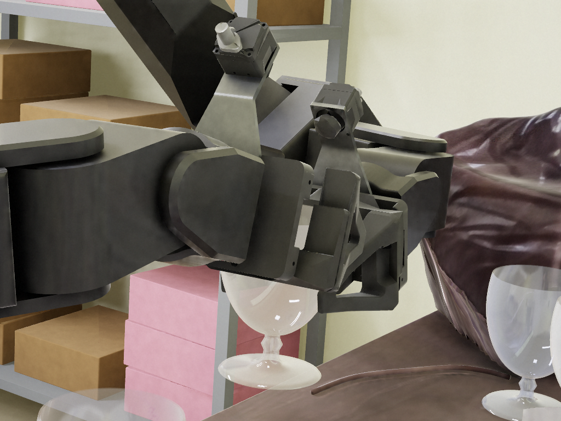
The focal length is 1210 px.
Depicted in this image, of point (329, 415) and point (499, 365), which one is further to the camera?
point (499, 365)

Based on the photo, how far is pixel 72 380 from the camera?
266.6 centimetres

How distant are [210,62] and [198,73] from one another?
1.6cm

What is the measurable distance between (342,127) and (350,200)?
0.145 m

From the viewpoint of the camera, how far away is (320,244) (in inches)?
26.06

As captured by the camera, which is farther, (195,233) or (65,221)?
(195,233)

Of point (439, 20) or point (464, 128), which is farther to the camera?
point (439, 20)

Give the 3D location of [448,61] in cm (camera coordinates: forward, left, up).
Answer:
(238.5, -33.3, 29.4)

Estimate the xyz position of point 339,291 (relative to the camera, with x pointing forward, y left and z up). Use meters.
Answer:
(0.829, -0.040, -0.055)

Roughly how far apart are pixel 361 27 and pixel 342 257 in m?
1.873

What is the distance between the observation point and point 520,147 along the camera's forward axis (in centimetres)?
108.9

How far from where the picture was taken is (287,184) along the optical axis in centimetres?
65.1

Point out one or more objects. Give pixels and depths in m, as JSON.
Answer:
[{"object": "clear goblet", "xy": [278, 313], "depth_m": 0.742}]

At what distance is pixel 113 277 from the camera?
54.7cm

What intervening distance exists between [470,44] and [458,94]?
0.332 feet

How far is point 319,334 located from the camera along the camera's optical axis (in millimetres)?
2617

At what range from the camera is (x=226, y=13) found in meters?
1.093

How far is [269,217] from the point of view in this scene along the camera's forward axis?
2.144ft
